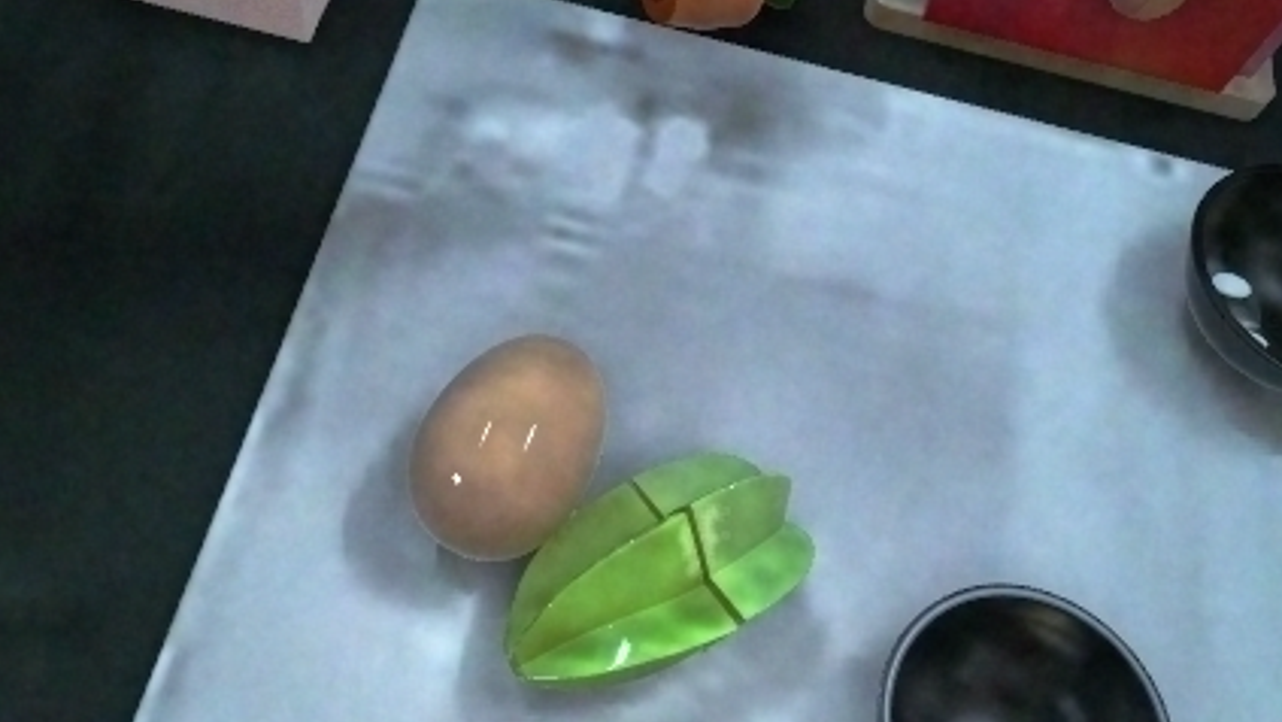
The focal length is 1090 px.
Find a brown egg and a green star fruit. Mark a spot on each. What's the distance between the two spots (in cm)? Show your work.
Brown egg: pixel (507, 450), depth ≈ 24.4 cm
Green star fruit: pixel (622, 623), depth ≈ 24.5 cm
Difference in the image plane ≈ 4.6 cm
Depth difference = 24.5 - 24.4 = 0.1 cm
Distance = sqrt(difference in the image plane^2 + depth difference^2) = sqrt(4.6^2 + 0.1^2) = 4.6 cm
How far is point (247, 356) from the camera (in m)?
0.30
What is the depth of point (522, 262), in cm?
31.7
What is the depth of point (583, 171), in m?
0.33
